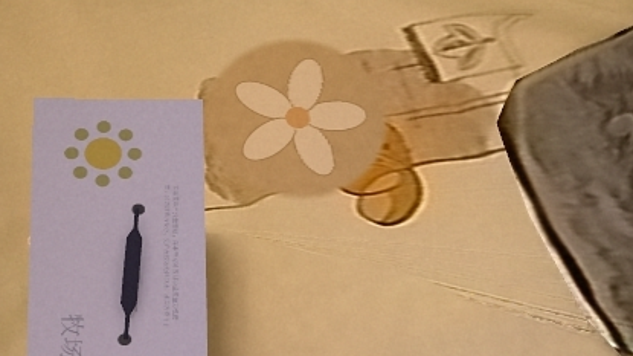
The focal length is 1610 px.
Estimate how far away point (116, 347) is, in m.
1.096
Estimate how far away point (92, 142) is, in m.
1.157
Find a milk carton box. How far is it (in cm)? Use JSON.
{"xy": [95, 156], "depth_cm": 115.3}
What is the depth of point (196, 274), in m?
1.128
